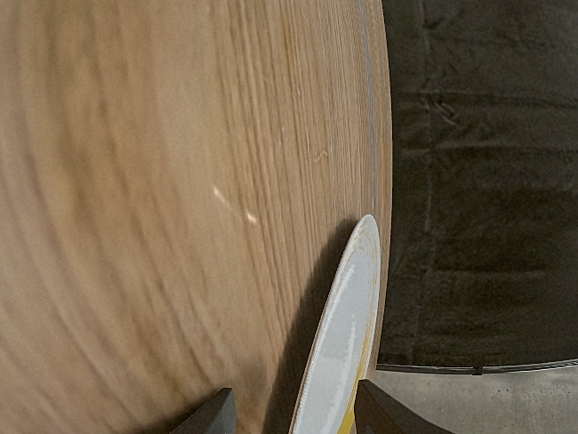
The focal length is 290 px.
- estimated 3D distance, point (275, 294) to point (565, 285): 82.0 cm
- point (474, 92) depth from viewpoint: 42.2 cm
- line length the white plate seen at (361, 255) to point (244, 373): 15.4 cm
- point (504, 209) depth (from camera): 49.3 cm
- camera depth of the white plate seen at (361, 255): 22.3 cm
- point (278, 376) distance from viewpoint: 11.6 cm
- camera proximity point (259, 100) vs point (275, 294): point (259, 100)
